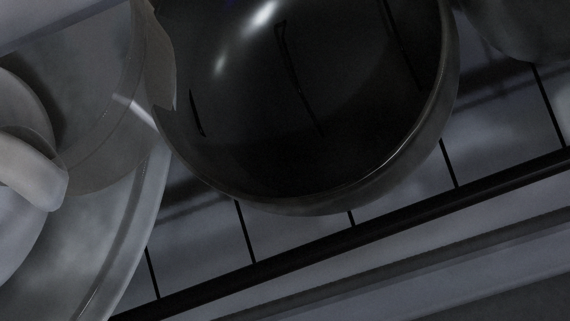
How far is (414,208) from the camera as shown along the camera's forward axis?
15.08 inches

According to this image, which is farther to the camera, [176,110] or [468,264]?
[468,264]

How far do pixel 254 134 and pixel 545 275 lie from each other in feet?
0.384

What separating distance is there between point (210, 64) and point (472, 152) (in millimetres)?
109

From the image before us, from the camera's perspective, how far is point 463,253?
0.447 metres

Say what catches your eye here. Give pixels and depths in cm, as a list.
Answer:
- dish rack (513,176): 37.5 cm

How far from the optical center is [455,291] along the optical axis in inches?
17.46

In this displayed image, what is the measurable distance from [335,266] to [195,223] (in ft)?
0.208

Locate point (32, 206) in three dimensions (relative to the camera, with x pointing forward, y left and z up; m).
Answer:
(0.410, 0.086, -0.016)

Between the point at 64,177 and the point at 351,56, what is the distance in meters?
0.115

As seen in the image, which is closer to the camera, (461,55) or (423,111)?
(423,111)

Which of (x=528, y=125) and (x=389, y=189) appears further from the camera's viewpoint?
(x=528, y=125)

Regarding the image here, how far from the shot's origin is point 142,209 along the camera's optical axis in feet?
1.325

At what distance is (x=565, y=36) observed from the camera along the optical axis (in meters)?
0.373

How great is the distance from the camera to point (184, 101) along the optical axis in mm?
419

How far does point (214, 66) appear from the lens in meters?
0.432

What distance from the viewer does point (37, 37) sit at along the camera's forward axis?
8.81 inches

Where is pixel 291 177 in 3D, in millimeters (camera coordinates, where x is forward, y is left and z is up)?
(419, -2, -6)
